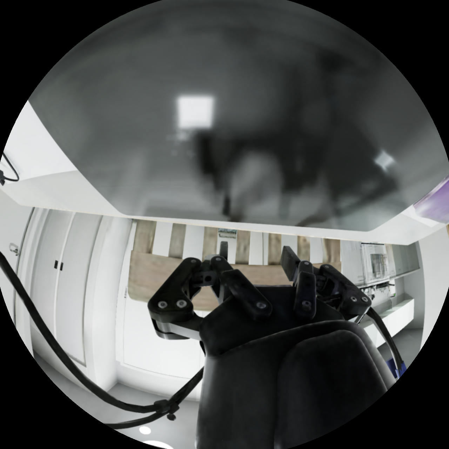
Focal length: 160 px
From the wrist camera view, how far is point [151, 237] from the fingertips, in centimeters?
=> 20.4 centimeters.
In gripper-forward terms, how far away is point [158, 261] from the tips, in centimeters?
=> 8.1 centimeters.
how much further forward from the fingertips to point [182, 248]
(in centimeters)
=> 10.2 centimeters.
Point [158, 261], left of the hand or right of it?
=> Left.
Lateral shift needed to align the end effector with point [182, 248], in centimeters?
=> Left 11.3 centimeters.
